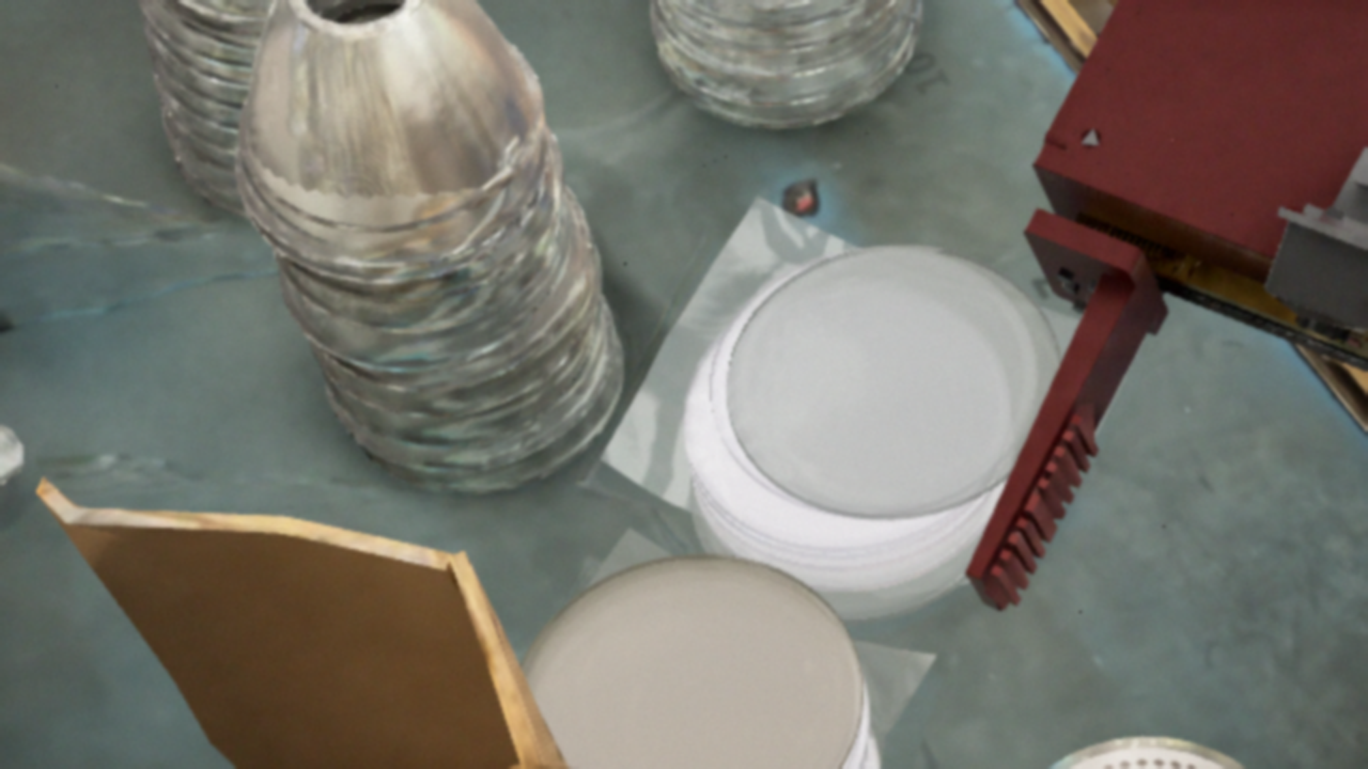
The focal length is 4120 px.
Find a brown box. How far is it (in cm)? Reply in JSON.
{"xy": [261, 658], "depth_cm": 91.9}
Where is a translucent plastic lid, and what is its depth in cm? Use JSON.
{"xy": [851, 411], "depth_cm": 105.5}
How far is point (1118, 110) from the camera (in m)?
0.908
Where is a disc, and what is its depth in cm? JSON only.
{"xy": [915, 567], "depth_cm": 104.5}
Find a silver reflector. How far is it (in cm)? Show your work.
Position in the image: (375, 105)
Endpoints: (239, 116), (542, 116)
Size in pixels = 542 - 239 = 303 px
Actual size ≈ 7.5 cm
Distance = focal length × actual size / size in pixels = 4120 × 7.5 / 303 = 102.0 cm
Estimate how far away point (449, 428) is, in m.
1.069
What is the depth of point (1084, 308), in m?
0.933
